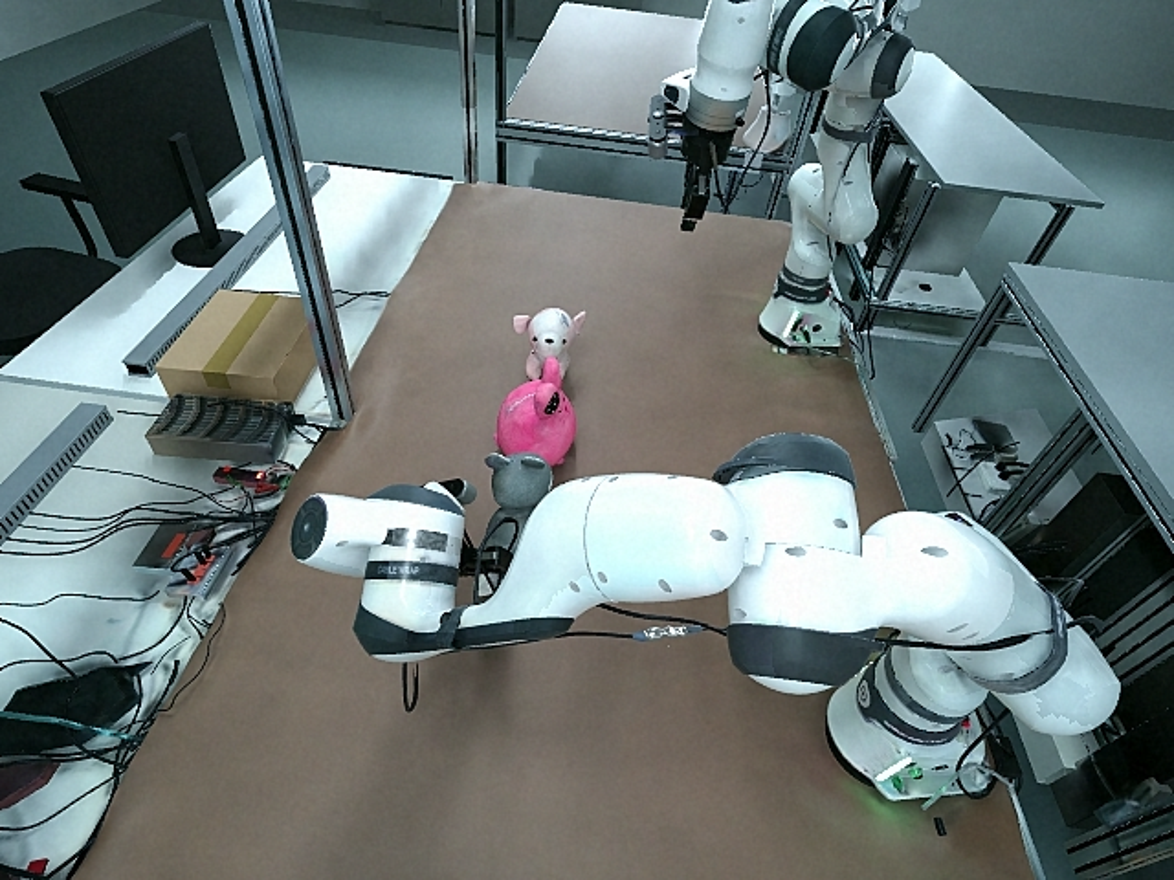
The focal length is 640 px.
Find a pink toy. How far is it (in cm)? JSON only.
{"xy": [529, 428], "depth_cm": 120.3}
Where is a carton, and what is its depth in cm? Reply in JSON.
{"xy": [254, 325], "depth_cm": 137.4}
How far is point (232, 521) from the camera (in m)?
1.120
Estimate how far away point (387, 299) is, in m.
1.620
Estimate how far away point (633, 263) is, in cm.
191.1
